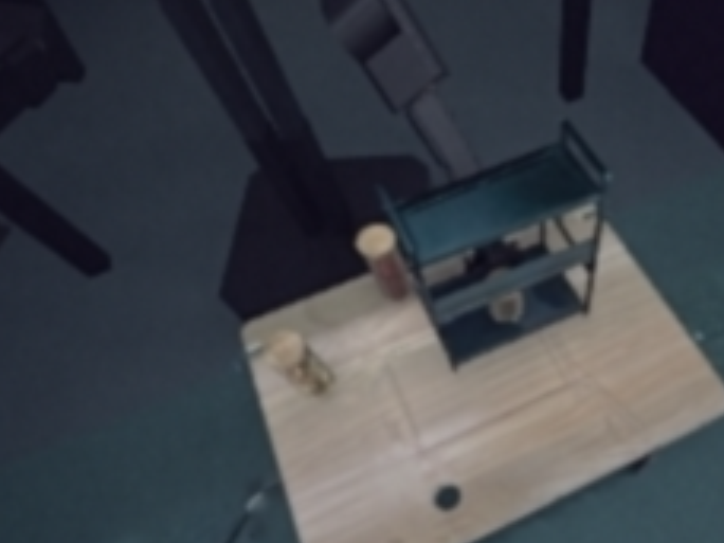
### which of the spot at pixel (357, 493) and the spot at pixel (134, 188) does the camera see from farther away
The spot at pixel (134, 188)

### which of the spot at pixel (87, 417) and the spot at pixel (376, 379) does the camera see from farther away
The spot at pixel (87, 417)

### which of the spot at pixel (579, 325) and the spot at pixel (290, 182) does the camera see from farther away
The spot at pixel (290, 182)

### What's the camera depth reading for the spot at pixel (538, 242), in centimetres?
102.6 centimetres

